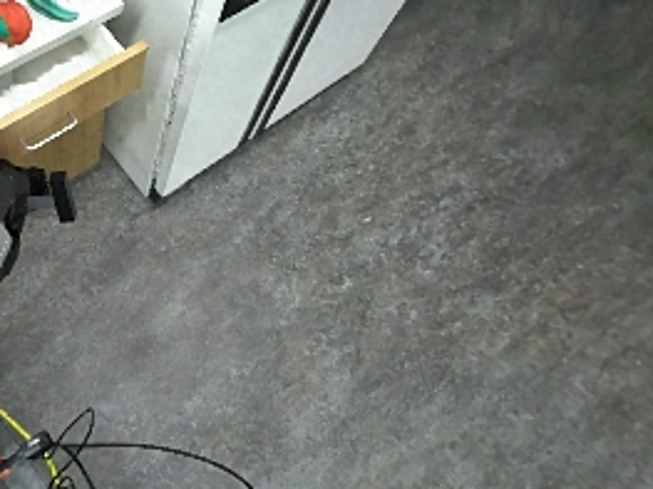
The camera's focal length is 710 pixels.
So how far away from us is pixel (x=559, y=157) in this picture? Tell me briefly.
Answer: 2.58 m from the camera.
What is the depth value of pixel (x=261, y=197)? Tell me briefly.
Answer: Estimated at 2.16 m.
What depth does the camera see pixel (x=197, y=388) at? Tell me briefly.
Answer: Estimated at 1.93 m.
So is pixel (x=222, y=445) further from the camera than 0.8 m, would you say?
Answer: Yes.
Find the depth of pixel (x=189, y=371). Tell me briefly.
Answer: Maybe 1.94 m.
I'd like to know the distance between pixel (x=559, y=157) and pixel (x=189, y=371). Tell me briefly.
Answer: Looks like 1.49 m.
